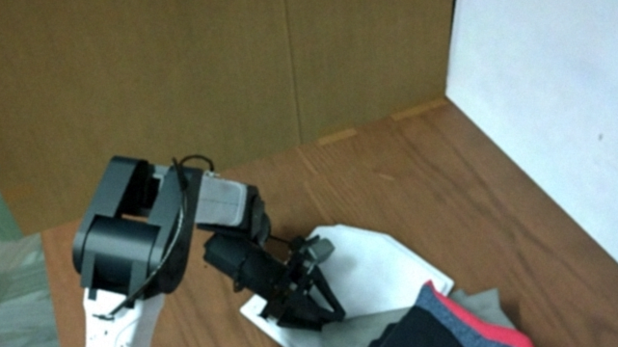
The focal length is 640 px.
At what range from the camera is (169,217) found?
589 mm

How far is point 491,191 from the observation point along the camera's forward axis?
108.7 cm

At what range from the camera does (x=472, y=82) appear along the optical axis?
1.182 m

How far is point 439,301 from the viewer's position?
2.684 feet

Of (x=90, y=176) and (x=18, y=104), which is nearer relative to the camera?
(x=18, y=104)

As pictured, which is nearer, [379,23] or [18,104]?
[18,104]

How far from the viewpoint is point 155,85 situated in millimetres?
1005

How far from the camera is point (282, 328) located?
89.7cm

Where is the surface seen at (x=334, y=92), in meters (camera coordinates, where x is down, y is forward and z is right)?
(-0.147, 1.159, 0.045)

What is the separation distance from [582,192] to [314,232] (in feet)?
1.367

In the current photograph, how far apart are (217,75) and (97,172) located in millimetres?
256

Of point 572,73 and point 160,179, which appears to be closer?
point 160,179

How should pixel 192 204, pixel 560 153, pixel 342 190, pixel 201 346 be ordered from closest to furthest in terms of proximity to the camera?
pixel 192 204 < pixel 201 346 < pixel 560 153 < pixel 342 190

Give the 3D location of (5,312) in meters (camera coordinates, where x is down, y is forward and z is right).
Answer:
(0.267, 1.206, -0.581)

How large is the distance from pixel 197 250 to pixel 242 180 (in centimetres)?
16.8

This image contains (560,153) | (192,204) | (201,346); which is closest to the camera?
(192,204)

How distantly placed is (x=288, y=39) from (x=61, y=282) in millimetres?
535

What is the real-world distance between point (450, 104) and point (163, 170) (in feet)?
2.491

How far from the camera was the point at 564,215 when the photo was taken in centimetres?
104.0

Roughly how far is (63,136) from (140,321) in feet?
1.646

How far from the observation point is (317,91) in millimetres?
1142

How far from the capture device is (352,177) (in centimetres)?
113.0

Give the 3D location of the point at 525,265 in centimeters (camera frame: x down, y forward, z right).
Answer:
(13.9, 97.3, 32.7)
